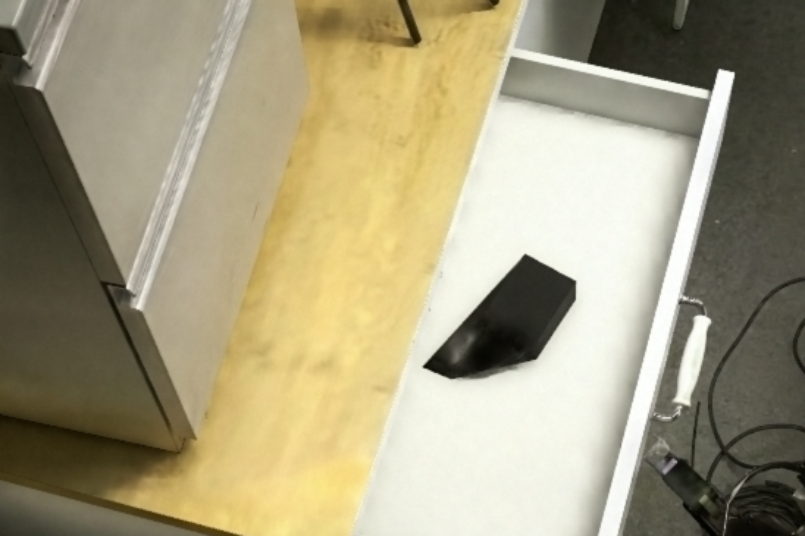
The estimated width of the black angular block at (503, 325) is 8 centimeters.
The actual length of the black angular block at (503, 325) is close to 14 centimeters.
